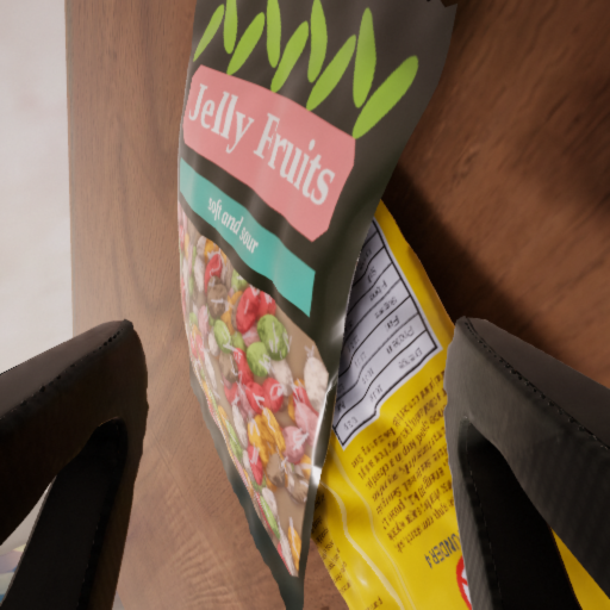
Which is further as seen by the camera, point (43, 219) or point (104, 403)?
point (43, 219)

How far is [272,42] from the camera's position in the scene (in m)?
0.153

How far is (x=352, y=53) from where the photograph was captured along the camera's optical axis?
123 millimetres

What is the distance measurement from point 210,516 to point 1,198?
0.808 feet

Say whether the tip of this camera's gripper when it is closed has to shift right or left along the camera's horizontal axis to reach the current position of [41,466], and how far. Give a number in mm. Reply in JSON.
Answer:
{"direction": "left", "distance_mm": 22}

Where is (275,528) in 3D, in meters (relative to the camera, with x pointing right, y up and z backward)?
(-0.008, -0.059, -0.174)

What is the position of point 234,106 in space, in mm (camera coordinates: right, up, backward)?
(-18, 50, -163)

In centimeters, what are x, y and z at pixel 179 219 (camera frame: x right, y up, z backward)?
(-3.9, 2.6, -20.1)

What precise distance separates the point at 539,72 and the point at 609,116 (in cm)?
1.4

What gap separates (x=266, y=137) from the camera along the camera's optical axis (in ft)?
0.502

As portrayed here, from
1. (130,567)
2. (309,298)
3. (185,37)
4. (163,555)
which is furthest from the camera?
(130,567)

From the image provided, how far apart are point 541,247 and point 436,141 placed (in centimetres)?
3.1

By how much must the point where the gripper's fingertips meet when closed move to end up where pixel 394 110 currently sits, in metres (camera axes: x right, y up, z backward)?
(0.017, 0.040, -0.017)

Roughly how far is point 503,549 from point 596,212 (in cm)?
5.8

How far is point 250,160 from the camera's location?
0.517ft

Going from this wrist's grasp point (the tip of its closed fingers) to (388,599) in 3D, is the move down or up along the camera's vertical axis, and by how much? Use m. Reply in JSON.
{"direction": "down", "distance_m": 0.062}

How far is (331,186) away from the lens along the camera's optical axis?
0.127m

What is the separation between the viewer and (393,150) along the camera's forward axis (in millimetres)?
110

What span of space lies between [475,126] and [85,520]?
0.093 m

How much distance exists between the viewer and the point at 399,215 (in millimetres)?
147

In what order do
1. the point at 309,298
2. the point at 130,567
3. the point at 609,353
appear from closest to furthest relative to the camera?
the point at 609,353 → the point at 309,298 → the point at 130,567

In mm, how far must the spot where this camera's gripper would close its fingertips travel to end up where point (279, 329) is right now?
57

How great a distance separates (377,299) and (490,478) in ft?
0.203

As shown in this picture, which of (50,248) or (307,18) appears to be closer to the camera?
(307,18)

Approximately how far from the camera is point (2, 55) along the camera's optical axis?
340mm

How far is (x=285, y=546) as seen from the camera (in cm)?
17.1

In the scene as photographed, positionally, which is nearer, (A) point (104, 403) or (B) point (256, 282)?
(A) point (104, 403)
